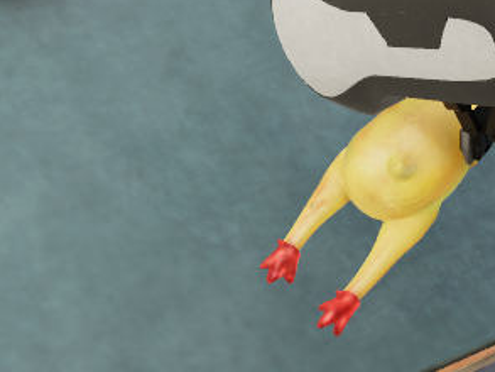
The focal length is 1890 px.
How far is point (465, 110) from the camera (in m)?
1.178
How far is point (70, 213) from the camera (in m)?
1.352
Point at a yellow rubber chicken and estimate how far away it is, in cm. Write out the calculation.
Location: (421, 163)
Edge pixels: (327, 170), (414, 243)
Size in the image = sqrt((414 - 327)^2 + (243 - 170)^2) = 114 px
Real size ≈ 7.3 cm
Distance from the camera = focal length * real size / size in the image = 1890 * 7.3 / 114 = 121.0 cm
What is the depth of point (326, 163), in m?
1.381
